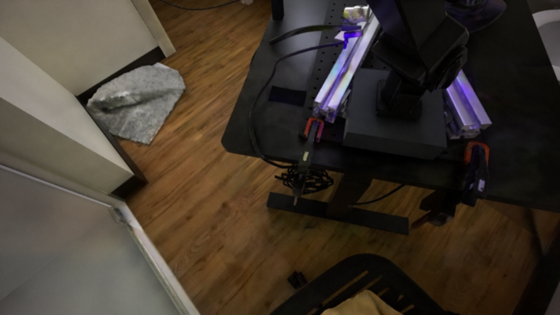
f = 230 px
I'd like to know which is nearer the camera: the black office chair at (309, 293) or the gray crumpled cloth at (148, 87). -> the black office chair
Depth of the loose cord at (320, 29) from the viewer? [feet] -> 1.5 feet
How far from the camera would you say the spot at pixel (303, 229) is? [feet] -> 3.5 feet
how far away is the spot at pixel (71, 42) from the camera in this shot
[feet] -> 4.2 feet
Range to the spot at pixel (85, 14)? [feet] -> 4.1 feet
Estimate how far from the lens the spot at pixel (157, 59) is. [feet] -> 5.5 feet
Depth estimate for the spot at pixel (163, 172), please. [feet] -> 4.1 feet
